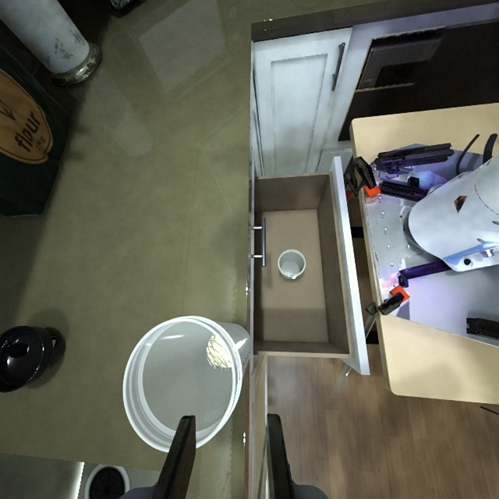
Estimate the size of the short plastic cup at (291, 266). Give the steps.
True size ≈ 10.0 cm
Edges: (291, 249), (291, 278)
Size in pixels = 278 - 249 = 29 px
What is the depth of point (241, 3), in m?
0.60
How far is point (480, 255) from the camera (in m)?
0.41
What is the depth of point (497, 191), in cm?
28.5
